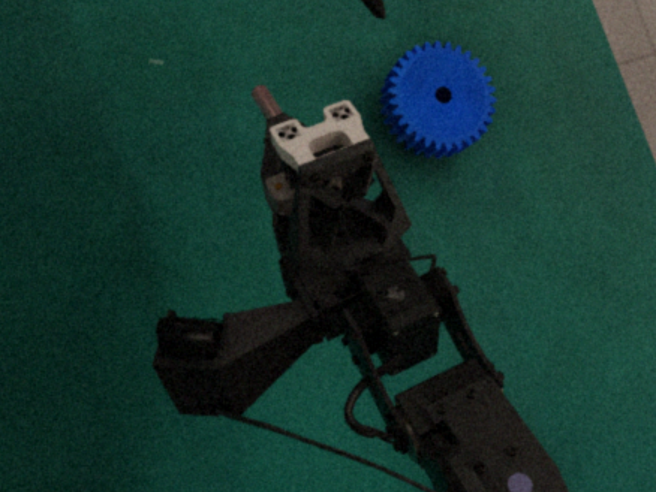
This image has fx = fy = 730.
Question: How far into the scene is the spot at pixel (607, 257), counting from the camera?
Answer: 67.2 cm

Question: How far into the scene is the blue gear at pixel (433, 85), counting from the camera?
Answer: 61.0 cm

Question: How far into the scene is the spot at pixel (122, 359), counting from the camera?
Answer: 58.9 cm

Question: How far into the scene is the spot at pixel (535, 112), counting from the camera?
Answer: 67.5 cm

